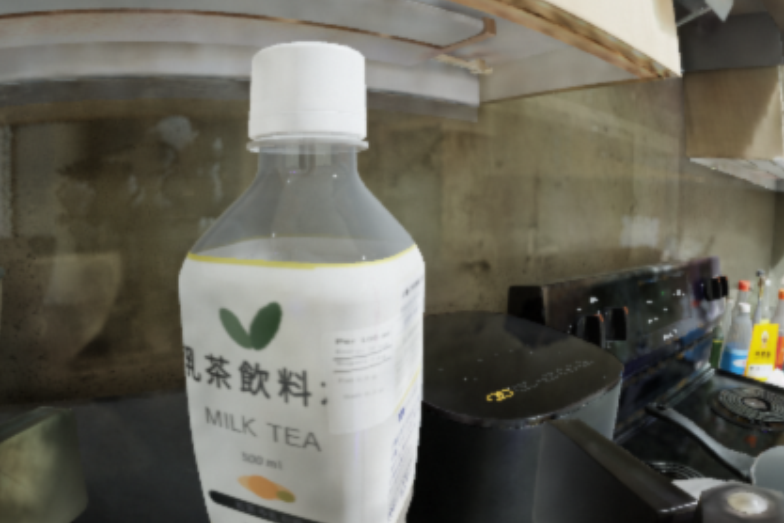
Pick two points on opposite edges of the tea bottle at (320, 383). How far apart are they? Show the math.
Physical size ≈ 6.4 cm
Edge pixels: (186, 383), (420, 383)
Size in the image = 420 - 186 = 234 px
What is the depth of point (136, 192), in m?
0.424
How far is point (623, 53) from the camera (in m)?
0.322
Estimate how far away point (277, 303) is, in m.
0.097
